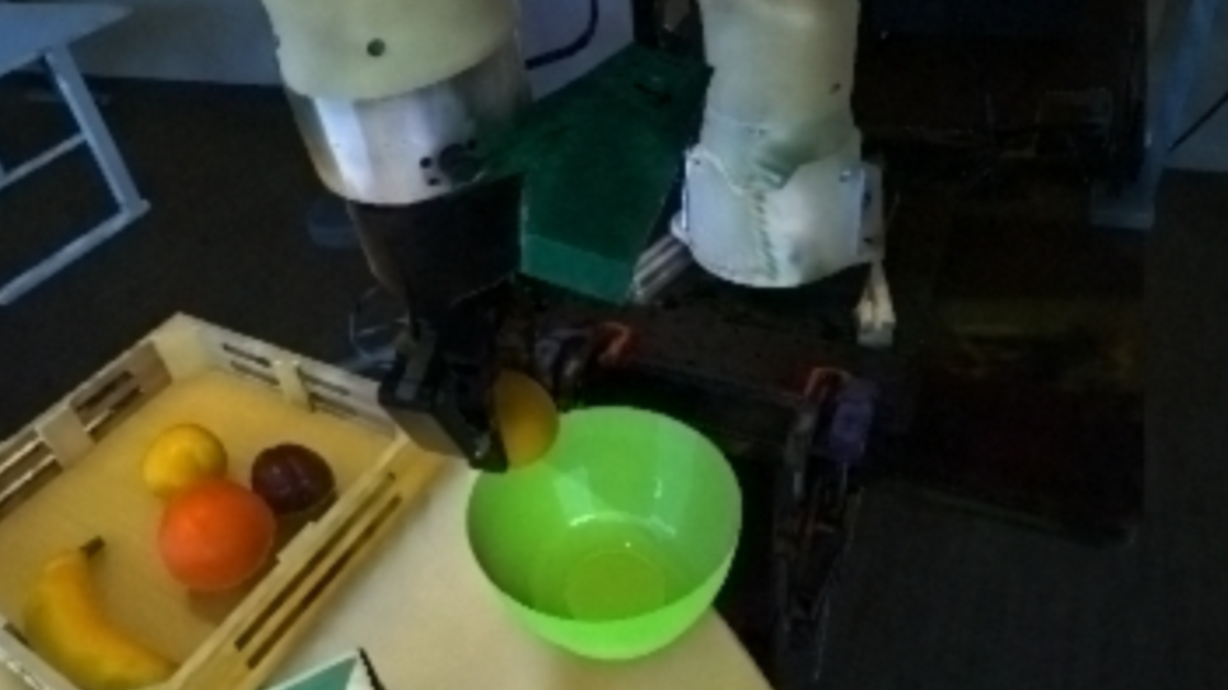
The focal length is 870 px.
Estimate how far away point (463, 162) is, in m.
0.302
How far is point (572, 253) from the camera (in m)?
0.285
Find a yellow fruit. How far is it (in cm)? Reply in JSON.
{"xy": [523, 418], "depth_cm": 44.1}
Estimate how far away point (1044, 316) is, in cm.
71.9
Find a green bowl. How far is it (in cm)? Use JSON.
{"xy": [593, 569], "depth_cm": 54.9}
